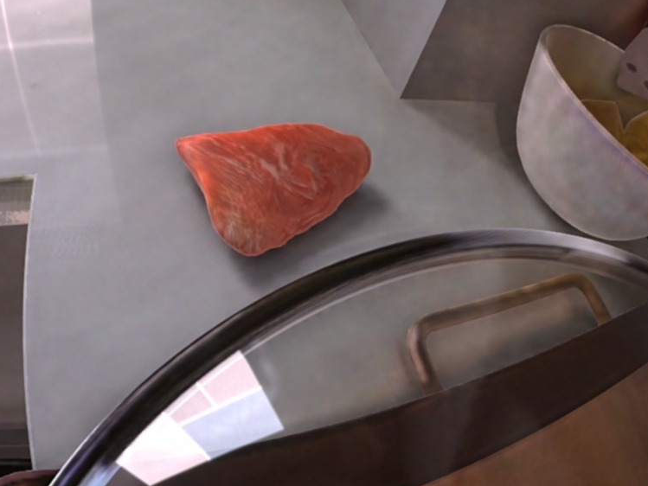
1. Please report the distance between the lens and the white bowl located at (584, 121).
16.1cm
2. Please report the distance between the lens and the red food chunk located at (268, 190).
16.6cm
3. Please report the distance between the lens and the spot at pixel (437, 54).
22.3cm
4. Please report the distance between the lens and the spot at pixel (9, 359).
38.6cm
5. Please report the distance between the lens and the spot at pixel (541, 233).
16.0cm
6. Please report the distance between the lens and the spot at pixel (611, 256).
16.2cm
